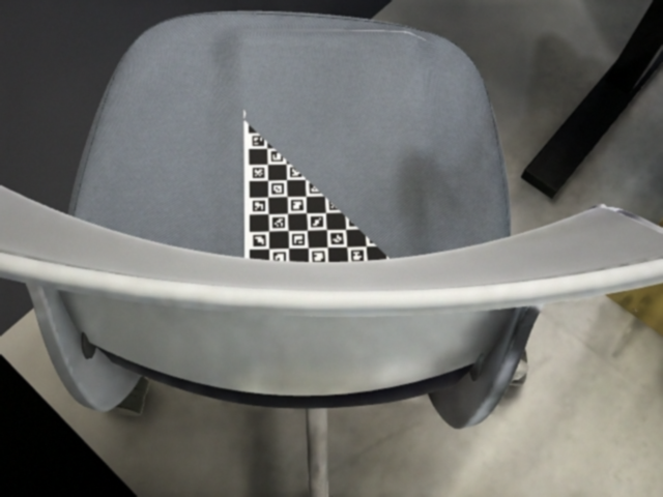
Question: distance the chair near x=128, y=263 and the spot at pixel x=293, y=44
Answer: 21.6 in

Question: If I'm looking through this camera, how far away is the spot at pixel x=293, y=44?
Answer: 34.6 in

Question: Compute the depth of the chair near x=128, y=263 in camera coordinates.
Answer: 15.5 in

